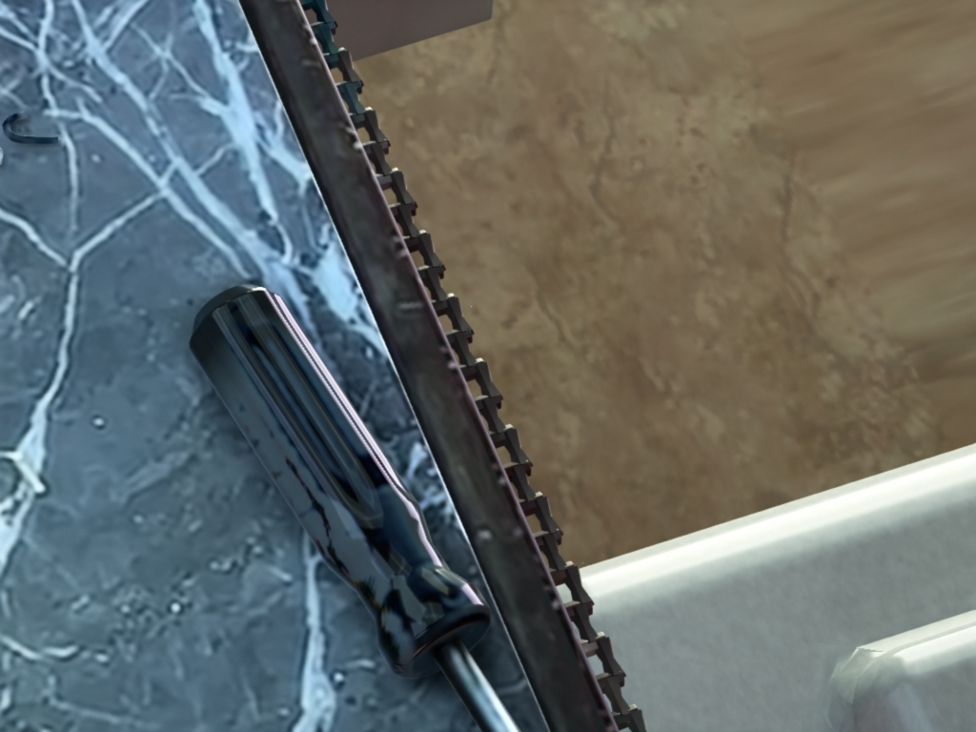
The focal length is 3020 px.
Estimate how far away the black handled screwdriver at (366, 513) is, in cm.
55.4
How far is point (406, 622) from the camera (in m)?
0.533
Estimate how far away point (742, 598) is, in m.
1.335
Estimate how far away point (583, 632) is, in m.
0.580
